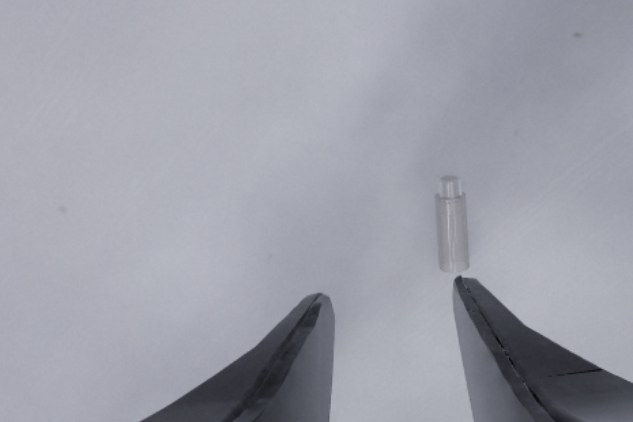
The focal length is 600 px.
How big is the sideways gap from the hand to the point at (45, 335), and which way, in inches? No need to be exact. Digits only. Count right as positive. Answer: -5
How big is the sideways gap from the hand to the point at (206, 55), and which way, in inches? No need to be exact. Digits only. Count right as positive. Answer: -2
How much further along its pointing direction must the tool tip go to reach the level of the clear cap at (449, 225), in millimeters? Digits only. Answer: 38
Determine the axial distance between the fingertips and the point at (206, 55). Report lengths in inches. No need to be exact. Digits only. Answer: 3
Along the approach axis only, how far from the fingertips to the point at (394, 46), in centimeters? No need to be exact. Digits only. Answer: 8
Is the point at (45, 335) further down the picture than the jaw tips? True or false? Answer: true
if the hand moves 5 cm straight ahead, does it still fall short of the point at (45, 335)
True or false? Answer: false
